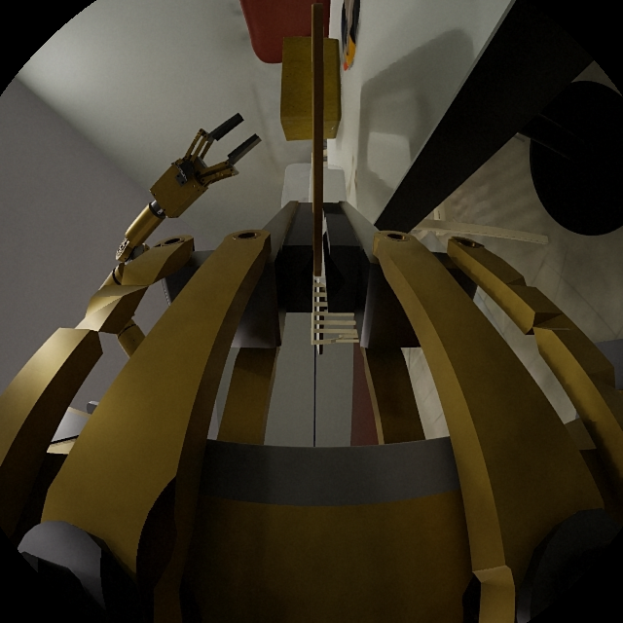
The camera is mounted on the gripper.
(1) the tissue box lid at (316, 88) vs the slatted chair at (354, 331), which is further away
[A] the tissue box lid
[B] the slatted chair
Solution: [B] the slatted chair
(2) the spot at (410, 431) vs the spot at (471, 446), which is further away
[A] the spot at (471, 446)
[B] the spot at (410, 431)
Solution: [B] the spot at (410, 431)
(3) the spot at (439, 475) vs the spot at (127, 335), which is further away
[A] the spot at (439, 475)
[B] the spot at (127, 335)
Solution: [B] the spot at (127, 335)
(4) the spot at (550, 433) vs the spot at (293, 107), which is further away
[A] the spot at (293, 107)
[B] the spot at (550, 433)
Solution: [A] the spot at (293, 107)
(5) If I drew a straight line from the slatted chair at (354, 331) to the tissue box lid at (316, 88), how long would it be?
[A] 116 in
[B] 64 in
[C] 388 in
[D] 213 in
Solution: [B] 64 in
